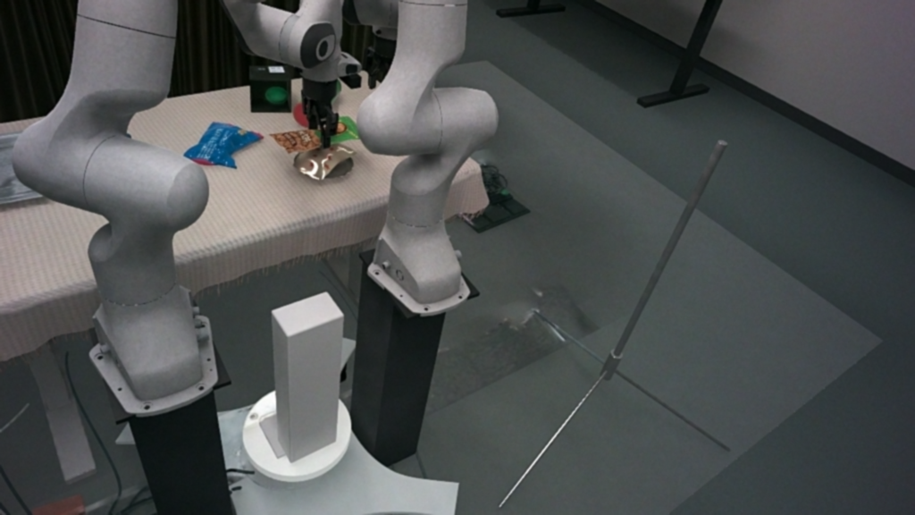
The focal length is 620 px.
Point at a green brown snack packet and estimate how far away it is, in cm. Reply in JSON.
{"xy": [292, 139], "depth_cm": 139.5}
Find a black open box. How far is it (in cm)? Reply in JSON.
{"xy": [258, 76], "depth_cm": 162.1}
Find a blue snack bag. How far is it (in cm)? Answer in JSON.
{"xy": [222, 135], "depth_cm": 146.7}
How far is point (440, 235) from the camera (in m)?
1.208
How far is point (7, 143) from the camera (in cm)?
137.4
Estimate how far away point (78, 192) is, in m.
0.789
